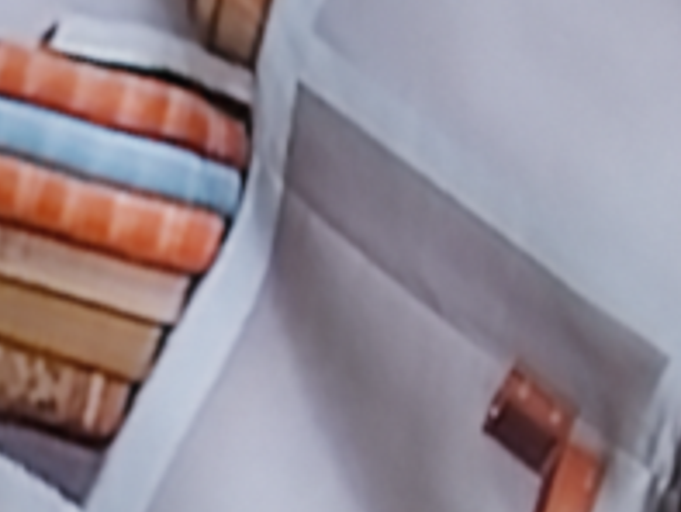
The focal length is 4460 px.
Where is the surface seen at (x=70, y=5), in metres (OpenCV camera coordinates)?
(-0.086, -0.080, 1.432)

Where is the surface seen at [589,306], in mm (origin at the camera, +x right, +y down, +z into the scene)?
(88, 18, 1578)

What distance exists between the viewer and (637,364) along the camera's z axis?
158.5cm

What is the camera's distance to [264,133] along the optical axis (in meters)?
1.48

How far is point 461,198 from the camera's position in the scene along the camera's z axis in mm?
1549

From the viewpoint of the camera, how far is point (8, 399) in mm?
1437

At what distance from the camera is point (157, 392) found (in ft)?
4.79

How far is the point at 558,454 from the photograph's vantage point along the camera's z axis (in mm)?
1563

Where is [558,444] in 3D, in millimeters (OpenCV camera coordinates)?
(76, 66, 1563)

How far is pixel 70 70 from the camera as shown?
1438mm

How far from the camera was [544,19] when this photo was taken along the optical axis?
1560mm

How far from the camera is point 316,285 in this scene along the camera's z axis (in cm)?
148.7
